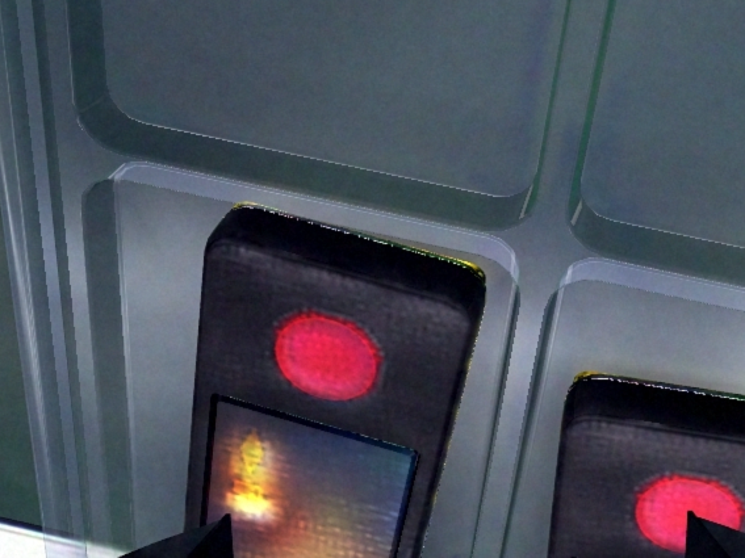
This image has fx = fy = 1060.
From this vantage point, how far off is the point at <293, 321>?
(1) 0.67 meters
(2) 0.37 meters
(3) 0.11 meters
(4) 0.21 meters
4

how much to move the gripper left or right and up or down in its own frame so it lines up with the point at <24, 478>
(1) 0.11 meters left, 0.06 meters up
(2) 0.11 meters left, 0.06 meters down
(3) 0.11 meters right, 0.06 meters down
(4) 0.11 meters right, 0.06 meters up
2

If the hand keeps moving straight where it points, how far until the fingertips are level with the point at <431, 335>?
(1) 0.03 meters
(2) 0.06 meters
2

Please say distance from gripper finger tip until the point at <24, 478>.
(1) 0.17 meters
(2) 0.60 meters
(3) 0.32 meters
1

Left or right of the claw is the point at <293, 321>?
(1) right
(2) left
2

